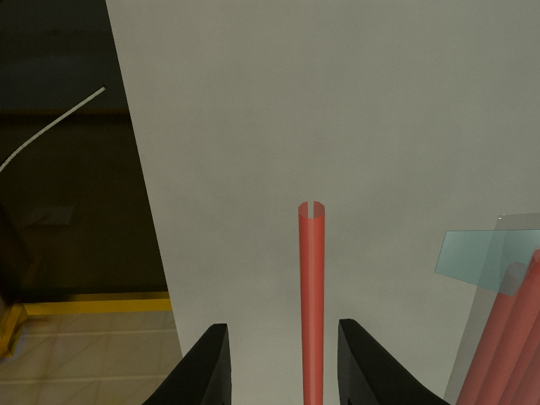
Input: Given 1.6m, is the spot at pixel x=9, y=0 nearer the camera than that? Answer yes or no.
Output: Yes.
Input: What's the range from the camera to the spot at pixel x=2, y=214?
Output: I'd say 1.12m.
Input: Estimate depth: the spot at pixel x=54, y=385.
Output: Approximately 1.15m.
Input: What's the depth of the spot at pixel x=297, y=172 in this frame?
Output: About 0.12m.
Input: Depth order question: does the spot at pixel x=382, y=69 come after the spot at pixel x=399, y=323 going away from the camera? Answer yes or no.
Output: No.
